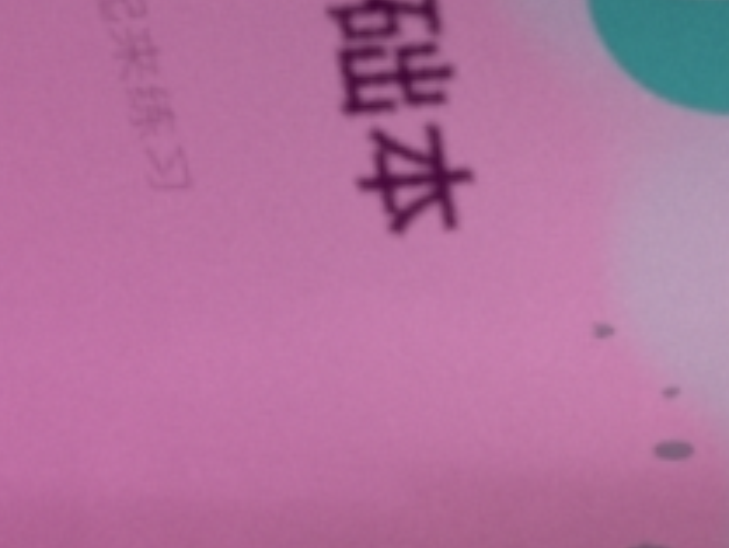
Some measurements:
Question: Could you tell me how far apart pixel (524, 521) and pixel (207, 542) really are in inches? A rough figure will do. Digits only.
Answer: 1

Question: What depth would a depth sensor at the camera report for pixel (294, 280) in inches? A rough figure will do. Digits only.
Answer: 5

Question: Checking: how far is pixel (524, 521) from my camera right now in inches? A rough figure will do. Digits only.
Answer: 6

